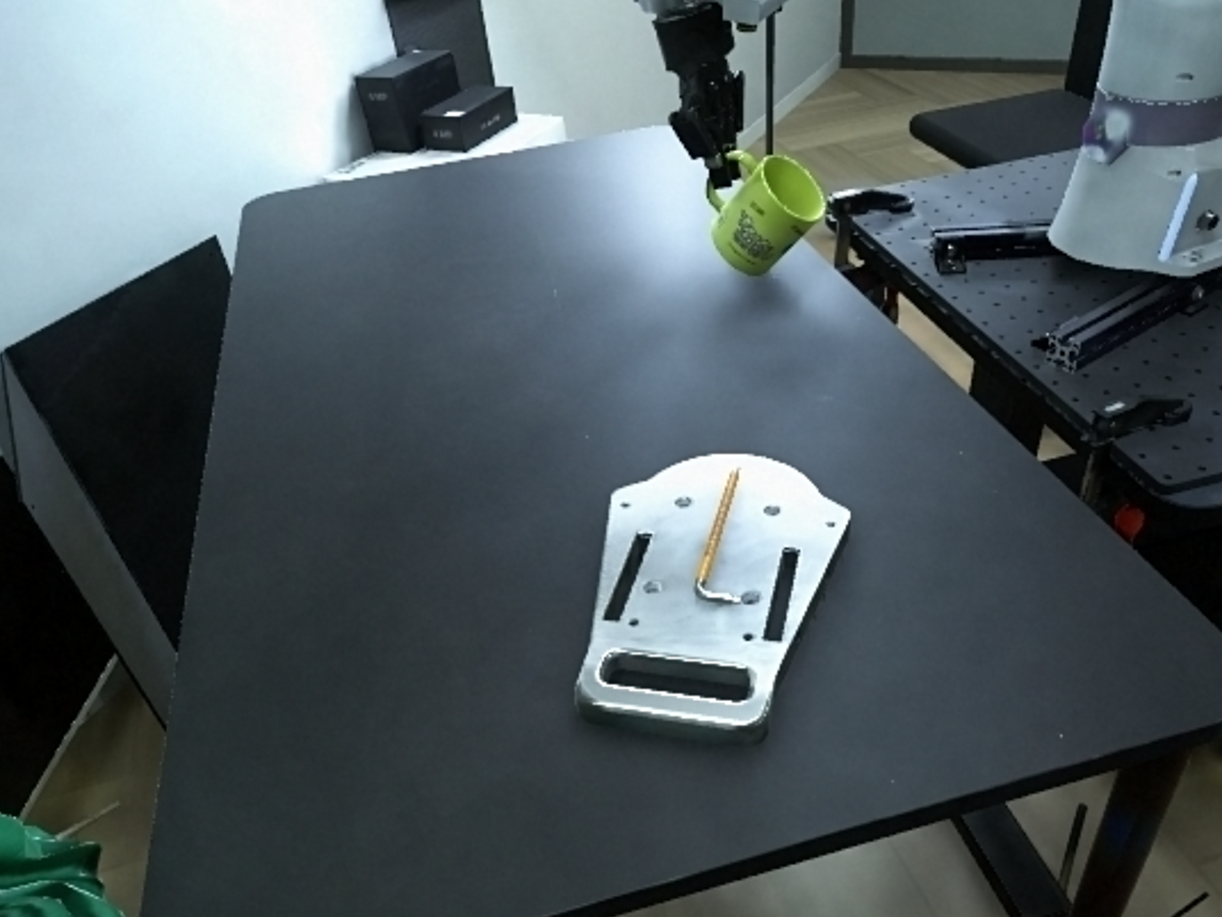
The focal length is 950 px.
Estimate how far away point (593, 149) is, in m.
1.48
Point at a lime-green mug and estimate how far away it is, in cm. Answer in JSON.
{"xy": [774, 215], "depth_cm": 99.4}
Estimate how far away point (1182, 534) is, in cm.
123.8
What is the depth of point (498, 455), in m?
0.86
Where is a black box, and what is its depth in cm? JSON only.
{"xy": [390, 115], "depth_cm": 188.7}
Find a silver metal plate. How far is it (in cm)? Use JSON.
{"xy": [680, 516], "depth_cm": 73.9}
